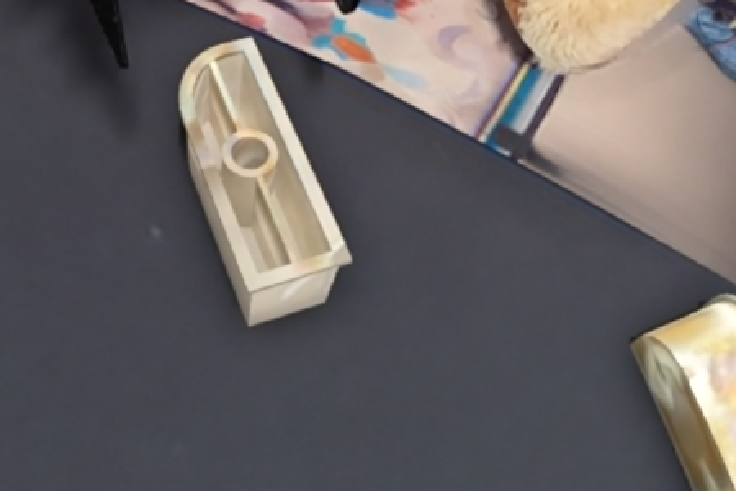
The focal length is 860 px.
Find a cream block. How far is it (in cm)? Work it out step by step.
Pixel: (249, 153)
Edges: (208, 49), (305, 307)
Size in pixels = sqrt((305 - 208)**2 + (307 - 49)**2) = 276 px
True size ~ 5.9 cm
Distance from the camera = focal length * true size / size in pixels = 860 * 5.9 / 276 = 18.4 cm
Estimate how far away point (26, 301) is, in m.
0.177
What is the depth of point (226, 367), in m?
0.173
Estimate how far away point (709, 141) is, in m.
0.682
